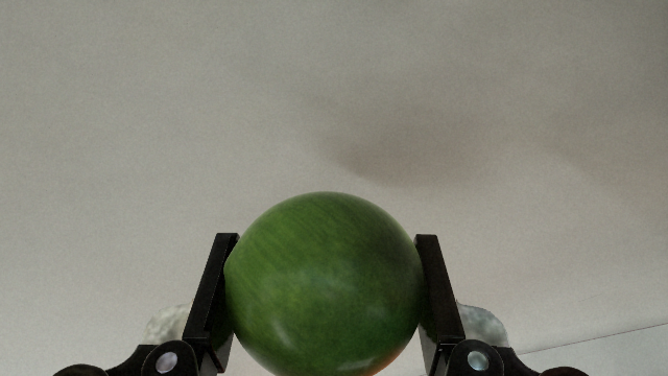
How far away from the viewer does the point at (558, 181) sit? 173 mm
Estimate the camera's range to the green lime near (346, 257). 95 mm
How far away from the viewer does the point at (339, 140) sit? 152 mm
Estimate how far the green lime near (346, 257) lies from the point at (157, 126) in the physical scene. 98 mm
